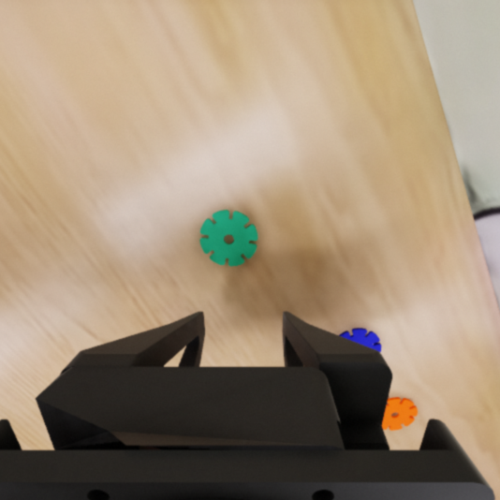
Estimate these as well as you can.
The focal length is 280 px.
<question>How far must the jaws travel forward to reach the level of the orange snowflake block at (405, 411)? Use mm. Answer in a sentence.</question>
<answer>Along the tool axis, the orange snowflake block at (405, 411) sits beyond the tool tip by 23 millimetres.</answer>
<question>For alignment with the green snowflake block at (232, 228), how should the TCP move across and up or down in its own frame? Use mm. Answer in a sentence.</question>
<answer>It's 6 millimetres to the left and 47 millimetres up in the gripper's frame.</answer>
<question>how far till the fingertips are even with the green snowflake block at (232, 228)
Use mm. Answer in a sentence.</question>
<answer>Only counting the approach direction, the green snowflake block at (232, 228) is forward of the fingertip plane by 22 millimetres.</answer>
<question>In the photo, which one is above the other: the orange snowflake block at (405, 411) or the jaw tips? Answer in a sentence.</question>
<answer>The jaw tips appear above the orange snowflake block at (405, 411) in the photo.</answer>
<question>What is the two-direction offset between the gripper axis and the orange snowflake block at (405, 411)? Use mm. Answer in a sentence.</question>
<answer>Lining the jaws up with the orange snowflake block at (405, 411) requires a translation of 118 millimetres to the right and 93 millimetres down.</answer>
